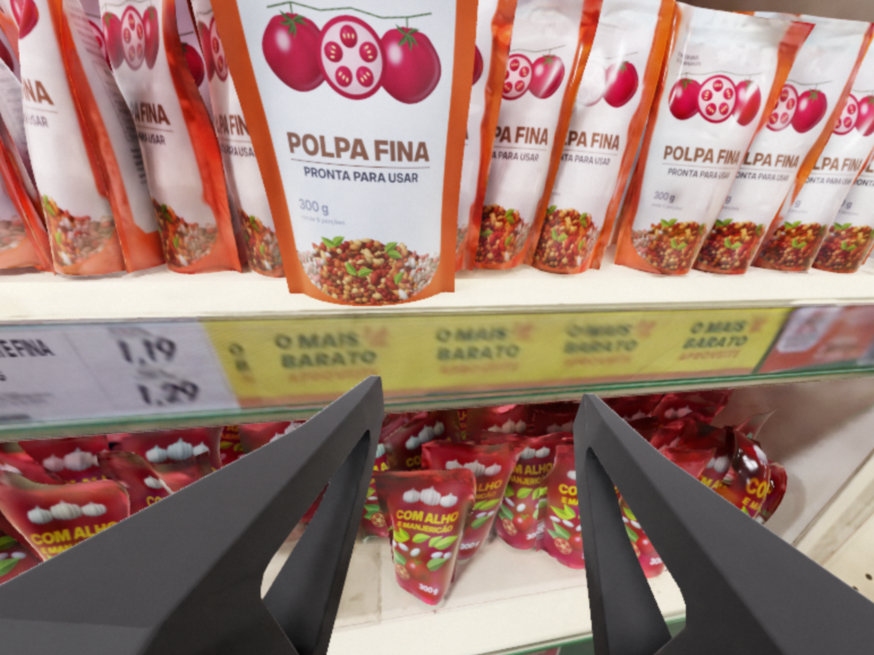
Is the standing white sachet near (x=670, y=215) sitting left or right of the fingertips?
Right.
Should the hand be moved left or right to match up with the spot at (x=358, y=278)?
Left.
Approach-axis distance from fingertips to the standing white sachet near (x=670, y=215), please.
238 millimetres.
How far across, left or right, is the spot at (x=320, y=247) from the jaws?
93 millimetres to the left.
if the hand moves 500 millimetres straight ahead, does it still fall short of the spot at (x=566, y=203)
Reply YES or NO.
NO.
